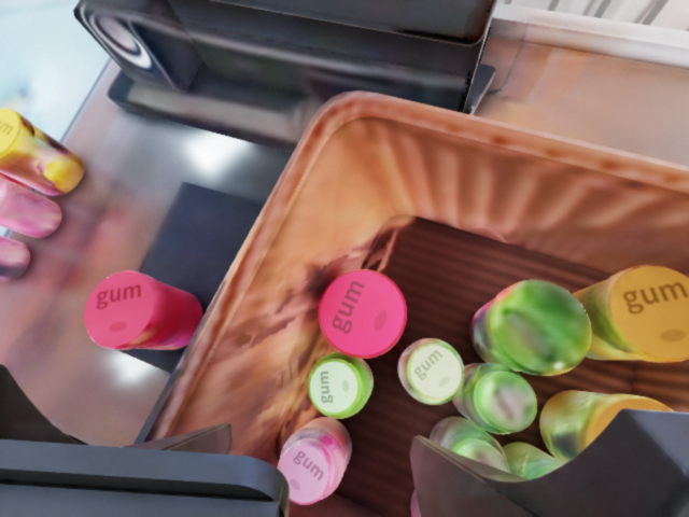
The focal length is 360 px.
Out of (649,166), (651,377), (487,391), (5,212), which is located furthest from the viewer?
(5,212)

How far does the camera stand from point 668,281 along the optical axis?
0.245 meters

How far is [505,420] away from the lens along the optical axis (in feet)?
0.765

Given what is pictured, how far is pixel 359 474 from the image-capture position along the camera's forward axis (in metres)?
0.311

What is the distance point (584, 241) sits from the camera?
28.4cm

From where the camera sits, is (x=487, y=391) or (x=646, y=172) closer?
(x=646, y=172)

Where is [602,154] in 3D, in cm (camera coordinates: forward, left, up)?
(18.9, -13.5, 5.5)

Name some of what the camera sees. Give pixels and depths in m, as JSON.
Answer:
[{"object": "yellow container", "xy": [50, 165], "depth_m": 0.408}]

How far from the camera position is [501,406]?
236 millimetres

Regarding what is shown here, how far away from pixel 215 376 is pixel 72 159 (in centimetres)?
39.5

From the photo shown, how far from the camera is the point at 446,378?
0.245 metres

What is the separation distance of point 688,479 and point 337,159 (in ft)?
0.725

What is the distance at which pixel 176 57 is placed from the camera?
402 millimetres

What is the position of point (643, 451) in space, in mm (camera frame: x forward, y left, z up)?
(45, -38, -24)

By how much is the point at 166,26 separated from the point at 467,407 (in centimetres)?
46.2

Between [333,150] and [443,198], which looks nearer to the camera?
[333,150]

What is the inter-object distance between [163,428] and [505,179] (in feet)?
0.803

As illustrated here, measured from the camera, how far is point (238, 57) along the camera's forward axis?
39.3 cm
